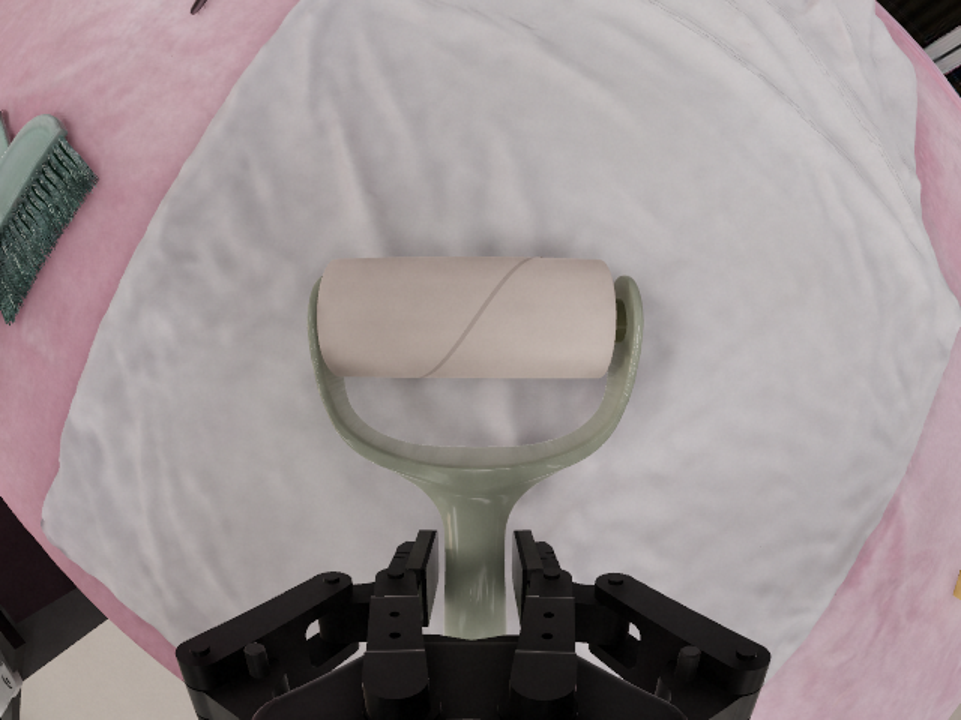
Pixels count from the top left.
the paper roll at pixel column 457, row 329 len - 98mm
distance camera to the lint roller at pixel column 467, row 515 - 147mm
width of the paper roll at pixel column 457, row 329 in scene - 42mm
